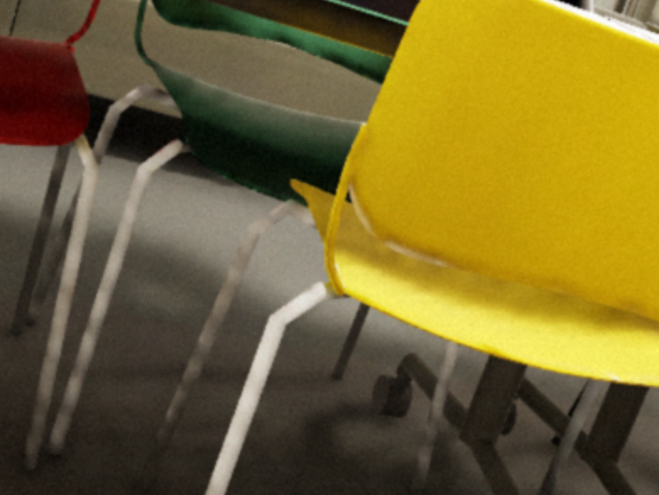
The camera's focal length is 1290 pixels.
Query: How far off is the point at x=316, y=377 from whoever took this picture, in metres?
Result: 2.22
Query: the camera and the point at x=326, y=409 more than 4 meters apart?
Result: no
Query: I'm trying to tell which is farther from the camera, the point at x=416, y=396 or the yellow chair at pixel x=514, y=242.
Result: point at x=416, y=396
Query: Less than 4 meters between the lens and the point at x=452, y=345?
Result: yes
